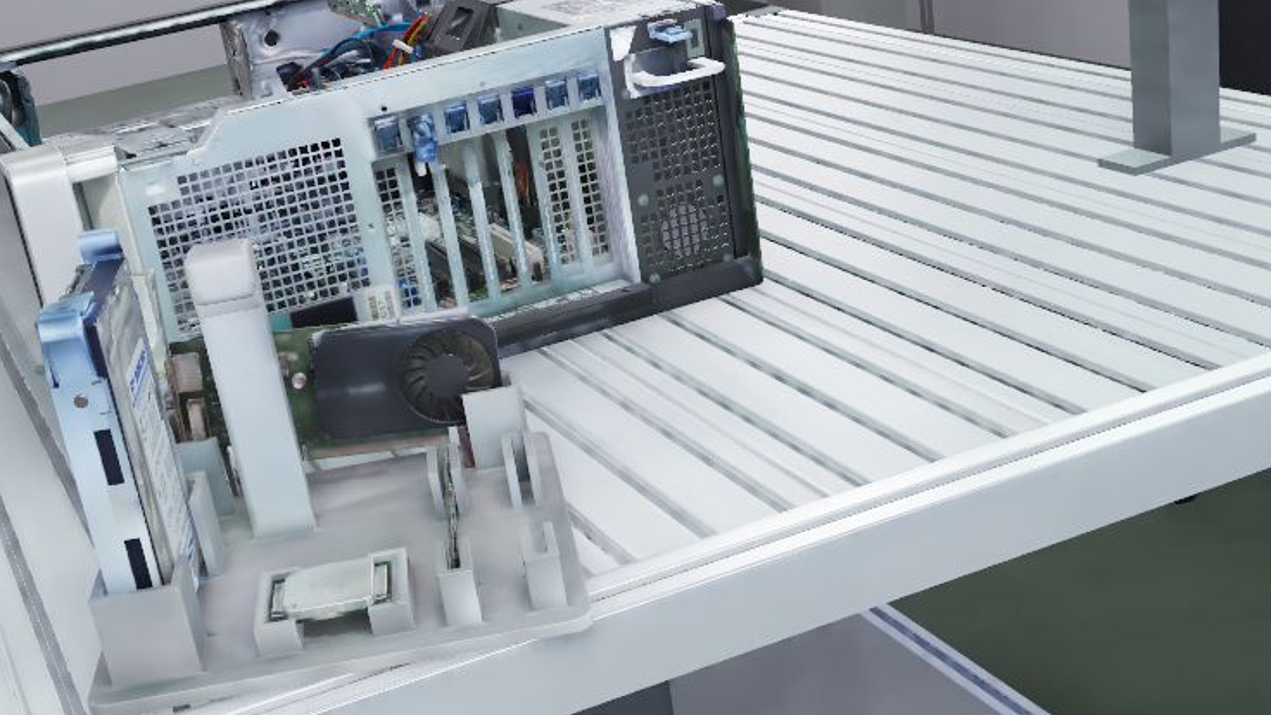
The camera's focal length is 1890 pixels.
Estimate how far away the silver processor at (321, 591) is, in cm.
80.6
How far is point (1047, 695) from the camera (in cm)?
226.1
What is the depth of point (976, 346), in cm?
100.5
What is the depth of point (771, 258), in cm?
120.7
